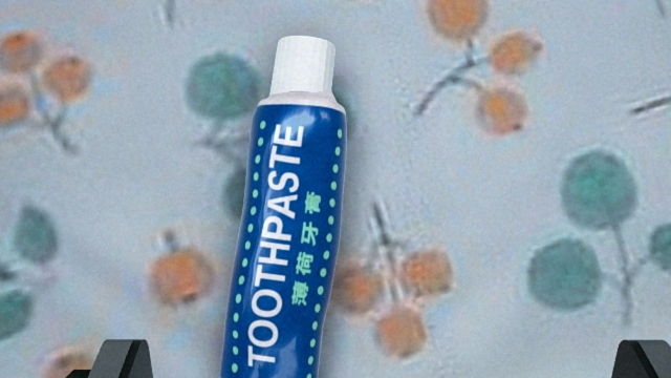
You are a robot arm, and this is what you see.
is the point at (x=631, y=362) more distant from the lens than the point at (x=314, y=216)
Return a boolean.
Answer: False
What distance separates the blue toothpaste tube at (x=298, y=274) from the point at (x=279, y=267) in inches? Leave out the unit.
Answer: 0.3
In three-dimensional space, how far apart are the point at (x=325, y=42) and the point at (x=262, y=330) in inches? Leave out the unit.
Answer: 4.4
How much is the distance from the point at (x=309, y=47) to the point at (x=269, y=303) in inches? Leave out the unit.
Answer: 3.9
